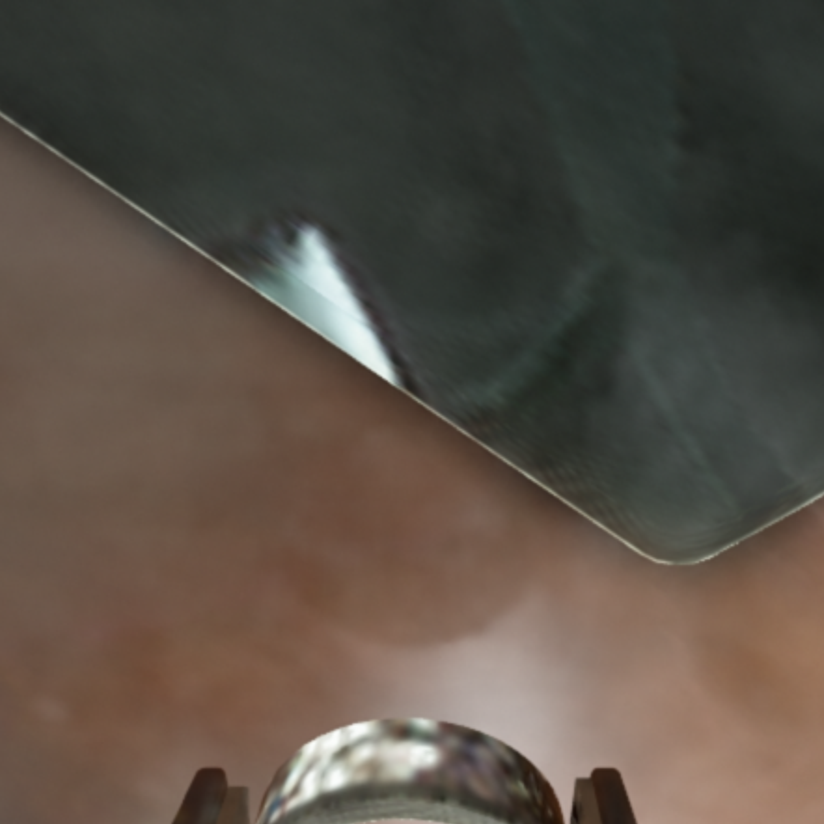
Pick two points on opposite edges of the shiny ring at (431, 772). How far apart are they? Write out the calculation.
Real span: about 4.0 cm
Edges: (259, 806), (560, 806)
Span in pixels = 560 - 259 = 301 px
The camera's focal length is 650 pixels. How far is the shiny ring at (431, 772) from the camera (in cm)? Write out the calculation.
Distance = focal length * real span / span in pixels = 650 * 4.0 / 301 = 8.6 cm
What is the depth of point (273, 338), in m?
0.10
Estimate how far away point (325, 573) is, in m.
0.12
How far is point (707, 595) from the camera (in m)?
0.12
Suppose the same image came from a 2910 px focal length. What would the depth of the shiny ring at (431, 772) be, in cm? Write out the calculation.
Distance = focal length * real span / span in pixels = 2910 * 4.0 / 301 = 38.7 cm
